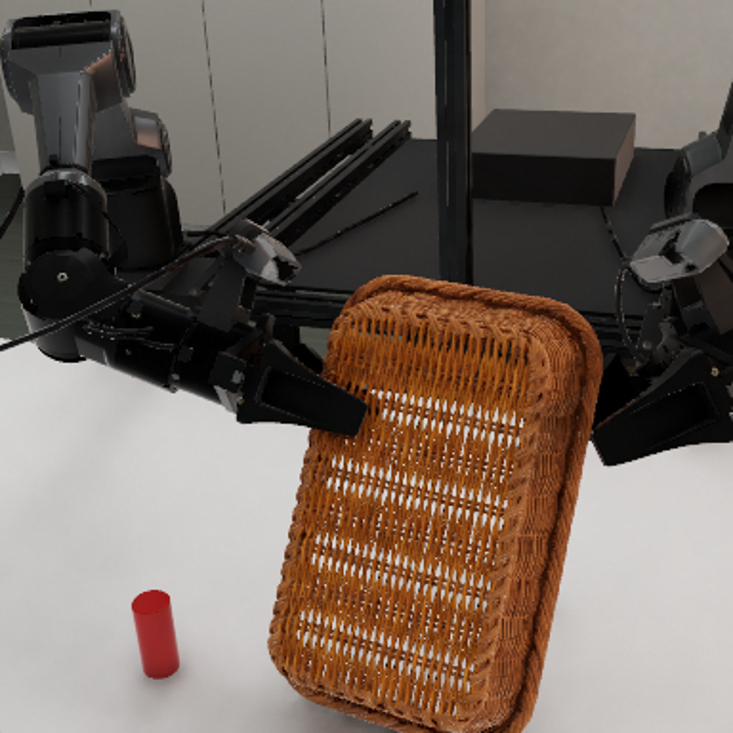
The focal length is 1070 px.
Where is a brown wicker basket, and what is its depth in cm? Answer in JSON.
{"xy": [512, 670], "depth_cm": 65.8}
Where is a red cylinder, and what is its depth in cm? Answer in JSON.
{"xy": [147, 619], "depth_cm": 73.4}
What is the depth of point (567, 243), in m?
1.370
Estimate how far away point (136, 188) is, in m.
1.132
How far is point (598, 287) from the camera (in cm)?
123.8
